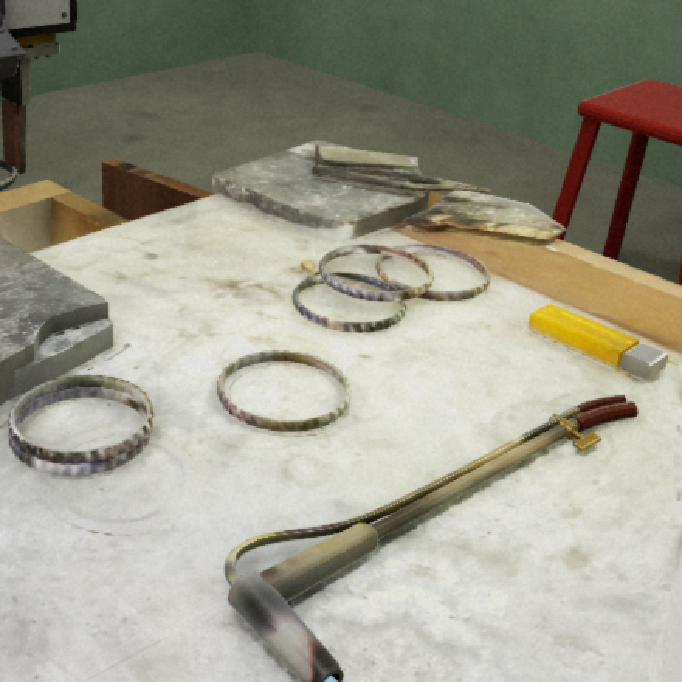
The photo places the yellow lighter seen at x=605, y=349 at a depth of 57.4 centimeters.
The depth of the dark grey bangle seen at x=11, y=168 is 71.4 centimeters.
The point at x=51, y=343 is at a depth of 53.0 centimeters.
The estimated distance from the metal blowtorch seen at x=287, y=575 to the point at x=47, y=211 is 53.8 centimeters.
